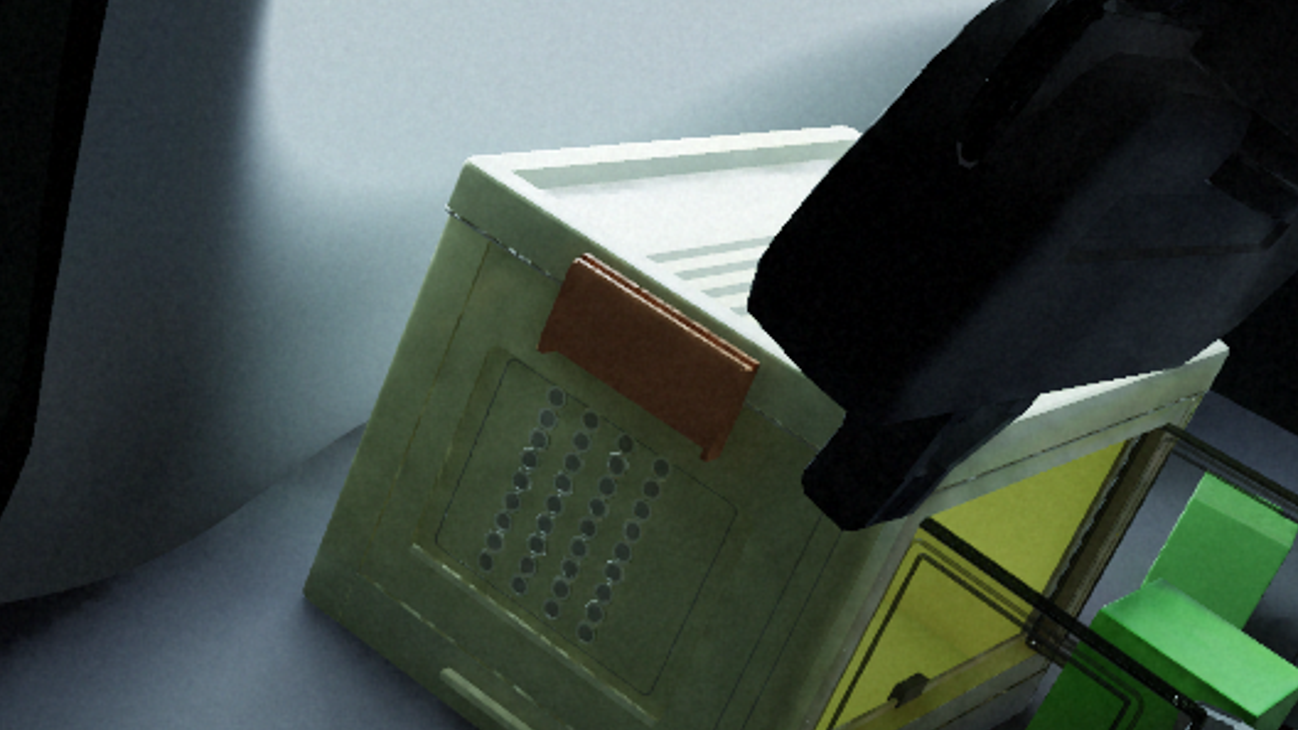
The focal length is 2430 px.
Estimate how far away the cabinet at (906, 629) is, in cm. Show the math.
True size ~ 29.1 cm
Edge pixels: (351, 464), (1206, 719)
Apparent size = sqrt((1206 - 351)**2 + (719 - 464)**2) = 892 px
Depth = focal length * true size / apparent size = 2430 * 29.1 / 892 = 79.3 cm
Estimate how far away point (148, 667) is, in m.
0.77
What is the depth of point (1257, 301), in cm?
56.4
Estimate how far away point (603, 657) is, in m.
0.78
